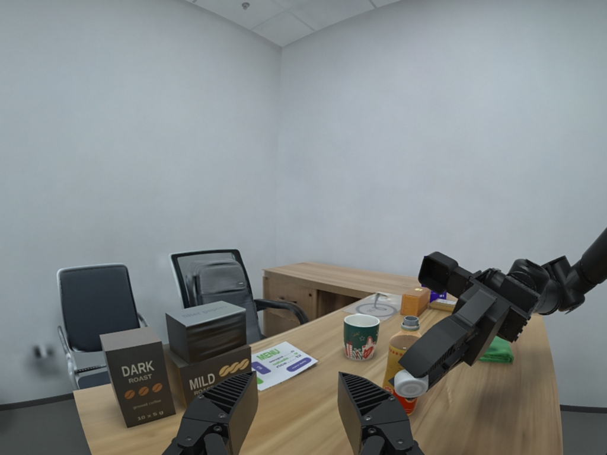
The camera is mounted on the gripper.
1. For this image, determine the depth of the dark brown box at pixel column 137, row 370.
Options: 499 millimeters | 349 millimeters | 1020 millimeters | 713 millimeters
349 millimeters
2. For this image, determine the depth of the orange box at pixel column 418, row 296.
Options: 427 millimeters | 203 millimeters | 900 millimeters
900 millimeters
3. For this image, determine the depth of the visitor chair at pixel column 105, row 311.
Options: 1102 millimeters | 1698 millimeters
1102 millimeters
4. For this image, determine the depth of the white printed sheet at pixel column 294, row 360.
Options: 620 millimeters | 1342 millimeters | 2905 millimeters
620 millimeters
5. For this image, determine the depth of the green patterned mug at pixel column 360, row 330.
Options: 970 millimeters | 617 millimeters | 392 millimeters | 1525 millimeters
617 millimeters
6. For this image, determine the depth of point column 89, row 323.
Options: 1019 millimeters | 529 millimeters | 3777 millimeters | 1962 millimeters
1019 millimeters
